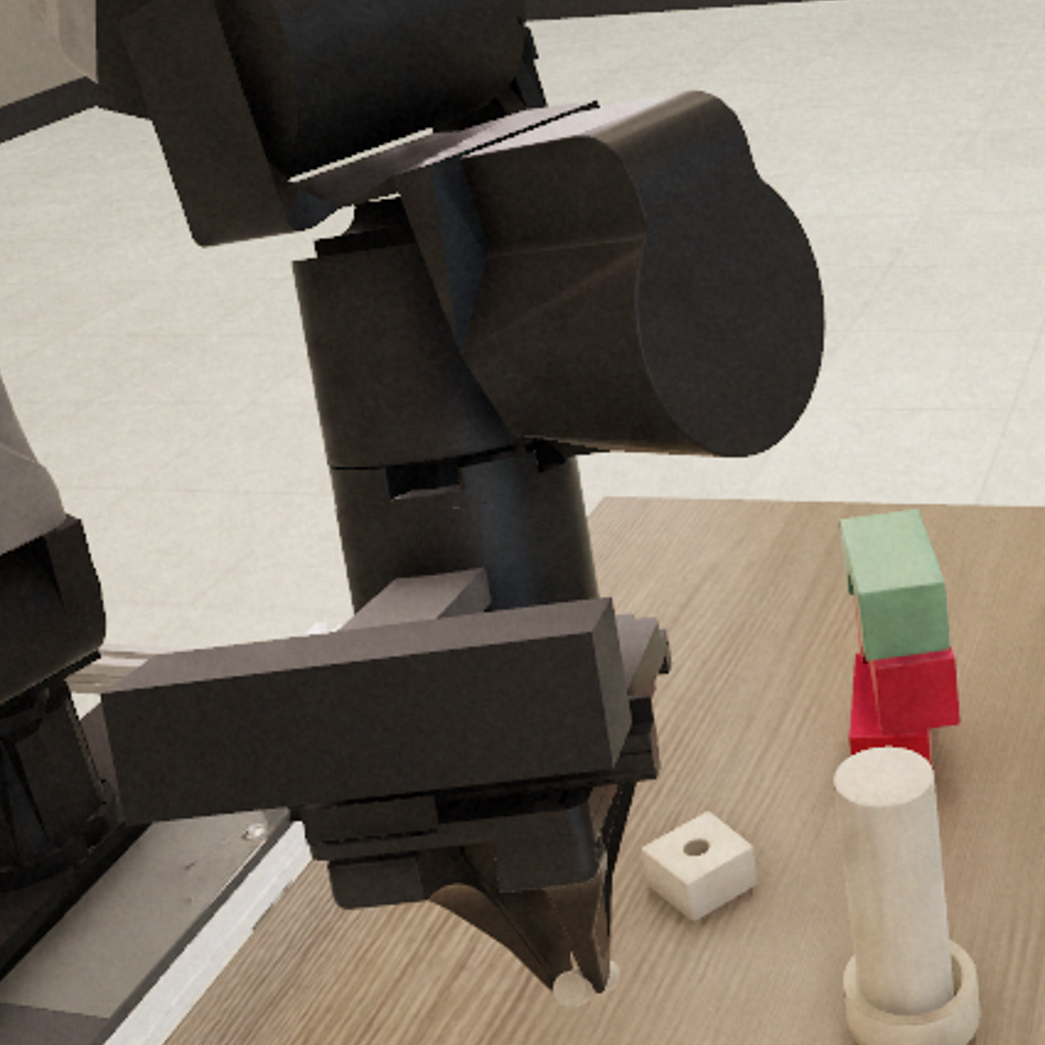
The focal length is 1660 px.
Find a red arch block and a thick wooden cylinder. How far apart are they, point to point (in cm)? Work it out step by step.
Red arch block: pixel (933, 704), depth ~ 61.1 cm
Thick wooden cylinder: pixel (888, 955), depth ~ 49.7 cm
Offset in the image plane ~ 6.1 cm
Depth offset = 61.1 - 49.7 = 11.4 cm
Total distance = sqrt(offset in the image plane**2 + depth offset**2) = sqrt(6.1**2 + 11.4**2) = 12.9 cm
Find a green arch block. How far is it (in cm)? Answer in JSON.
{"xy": [883, 547], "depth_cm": 62.6}
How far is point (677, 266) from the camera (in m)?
0.311
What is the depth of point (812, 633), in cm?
74.8
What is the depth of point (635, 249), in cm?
30.5
